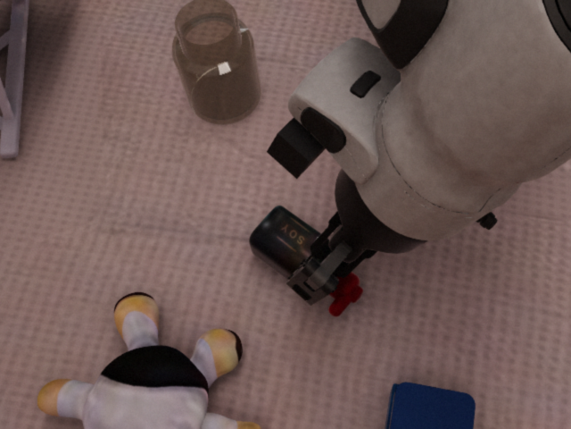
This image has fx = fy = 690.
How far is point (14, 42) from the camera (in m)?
0.728
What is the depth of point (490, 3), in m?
0.283
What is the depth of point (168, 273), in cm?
62.3
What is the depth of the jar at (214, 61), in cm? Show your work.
True size ≈ 7.4 cm
Edges: (175, 68), (255, 54)
Apparent size = √((255 − 175)² + (68 − 54)²) = 81 px
Distance = focal length × true size ÷ apparent size = 690 × 7.4 ÷ 81 = 63.0 cm
